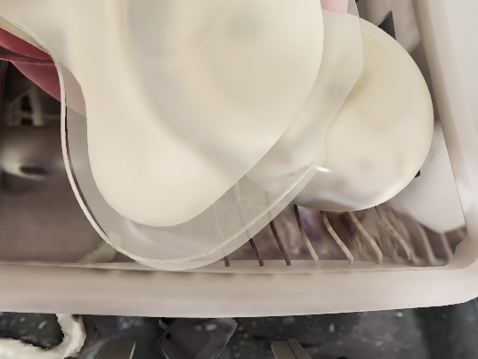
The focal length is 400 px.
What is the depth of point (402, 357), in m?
0.26
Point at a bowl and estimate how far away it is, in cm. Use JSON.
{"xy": [390, 99], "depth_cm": 19.5}
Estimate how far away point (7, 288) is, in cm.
14.6
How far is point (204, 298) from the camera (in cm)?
15.6
